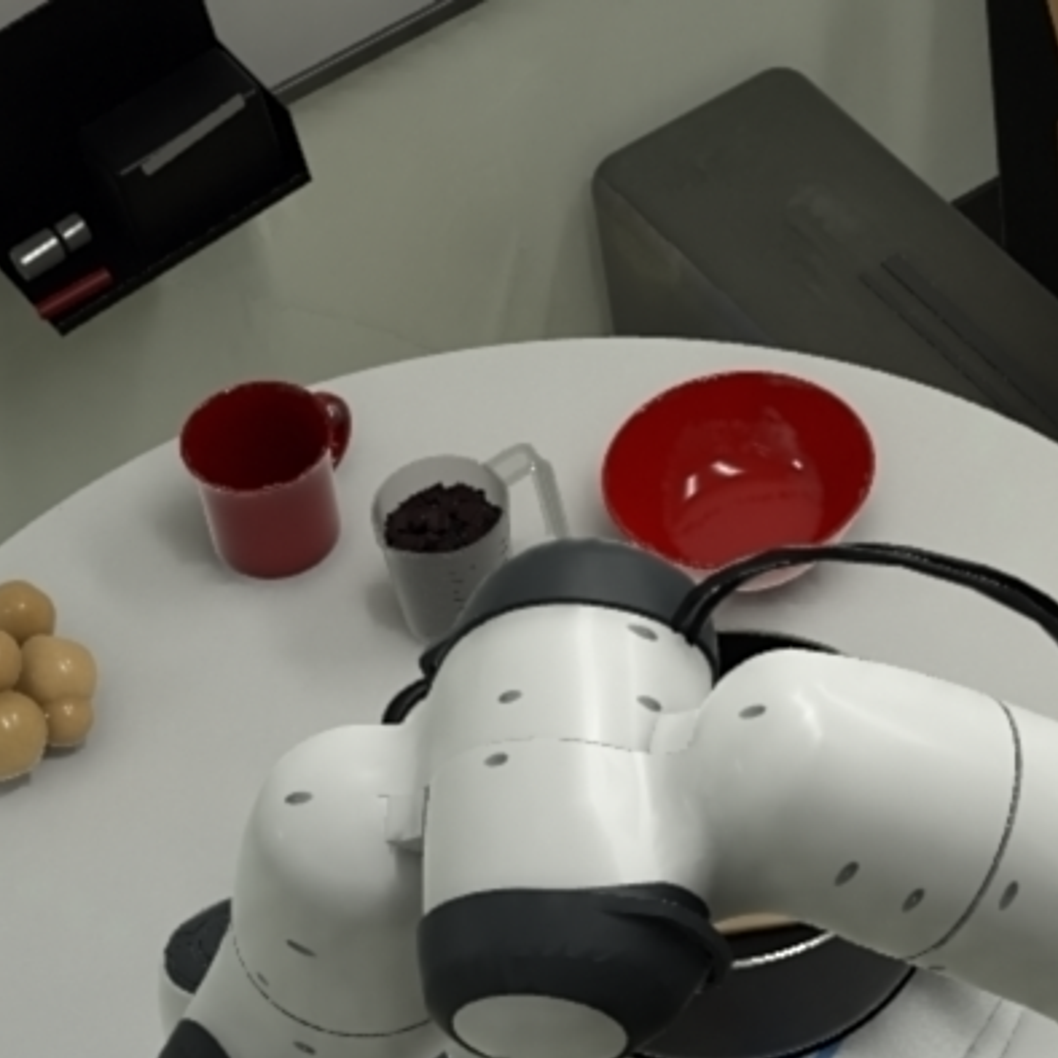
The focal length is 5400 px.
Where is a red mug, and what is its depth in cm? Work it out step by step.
Location: (285, 455)
Opposite edges: (265, 381), (265, 579)
Span in pixels = 579 - 381 = 198 px
Physical span: about 11.7 cm
Depth = focal length * physical span / span in pixels = 5400 * 11.7 / 198 = 319.1 cm
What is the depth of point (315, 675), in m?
3.155
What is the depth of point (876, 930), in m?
2.099
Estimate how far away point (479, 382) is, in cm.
329.8
